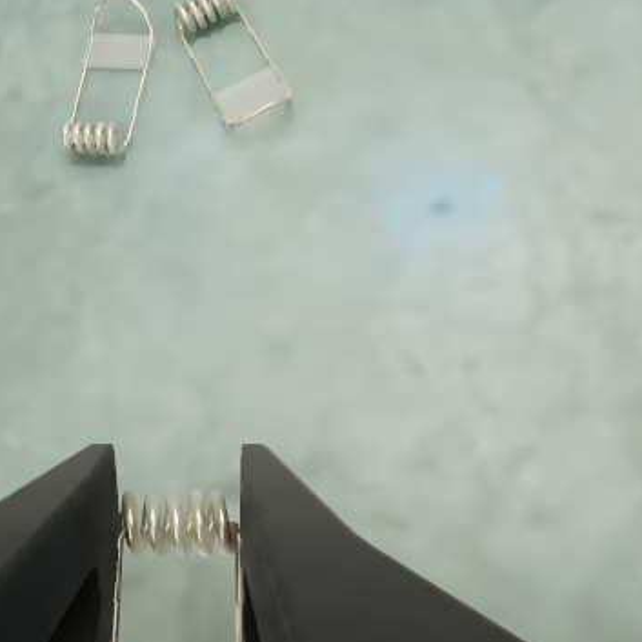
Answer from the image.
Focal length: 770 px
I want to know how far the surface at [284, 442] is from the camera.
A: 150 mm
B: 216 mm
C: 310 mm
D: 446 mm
A
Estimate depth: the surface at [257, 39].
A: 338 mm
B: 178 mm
B
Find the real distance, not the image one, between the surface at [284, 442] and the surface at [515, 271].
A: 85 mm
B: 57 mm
B
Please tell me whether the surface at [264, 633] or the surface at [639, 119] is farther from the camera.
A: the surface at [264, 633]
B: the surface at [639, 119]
B
